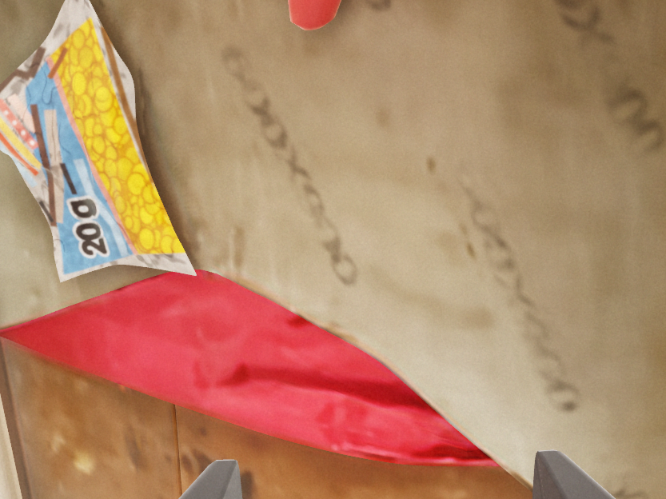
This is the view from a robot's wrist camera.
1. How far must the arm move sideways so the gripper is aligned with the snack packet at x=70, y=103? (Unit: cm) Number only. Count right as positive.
-9.1
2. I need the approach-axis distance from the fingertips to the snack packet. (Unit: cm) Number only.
18.8
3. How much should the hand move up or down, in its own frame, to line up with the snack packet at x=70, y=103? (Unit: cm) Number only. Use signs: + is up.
-1.5
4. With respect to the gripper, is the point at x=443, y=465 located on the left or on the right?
right
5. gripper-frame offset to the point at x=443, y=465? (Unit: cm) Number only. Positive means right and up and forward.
(2.3, -11.0, 13.1)
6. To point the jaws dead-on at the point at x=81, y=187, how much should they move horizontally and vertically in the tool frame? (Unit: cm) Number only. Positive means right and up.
(-9.2, -4.4)
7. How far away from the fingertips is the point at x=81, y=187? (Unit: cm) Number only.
21.5
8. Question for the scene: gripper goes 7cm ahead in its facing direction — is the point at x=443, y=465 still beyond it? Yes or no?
yes
